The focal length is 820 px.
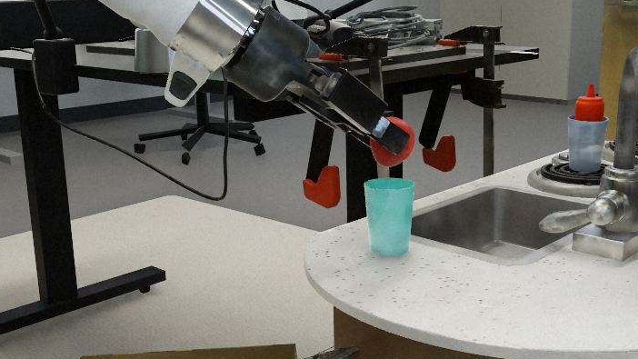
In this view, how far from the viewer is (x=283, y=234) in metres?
2.670

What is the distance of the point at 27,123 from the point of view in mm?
1868

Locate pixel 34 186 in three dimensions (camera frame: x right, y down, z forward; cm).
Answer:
(-66.0, 1.7, 190.3)

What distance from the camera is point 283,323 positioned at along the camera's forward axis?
198.1 cm

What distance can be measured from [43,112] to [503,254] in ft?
4.192

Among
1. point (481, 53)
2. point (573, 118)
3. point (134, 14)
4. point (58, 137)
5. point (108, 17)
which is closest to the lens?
point (134, 14)

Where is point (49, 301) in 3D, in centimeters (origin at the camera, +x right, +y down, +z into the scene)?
(-64.9, 29.3, 197.0)

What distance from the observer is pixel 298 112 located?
1.080 metres

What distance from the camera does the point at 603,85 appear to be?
1270 millimetres

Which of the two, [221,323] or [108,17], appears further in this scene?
[221,323]

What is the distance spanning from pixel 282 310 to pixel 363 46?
1.159 m

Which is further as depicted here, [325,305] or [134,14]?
[325,305]

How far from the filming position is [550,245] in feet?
2.581

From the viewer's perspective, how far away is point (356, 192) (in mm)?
1205

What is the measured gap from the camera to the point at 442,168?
1.292 meters

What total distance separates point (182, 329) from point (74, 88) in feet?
2.899

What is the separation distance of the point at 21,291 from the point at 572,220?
5.936ft
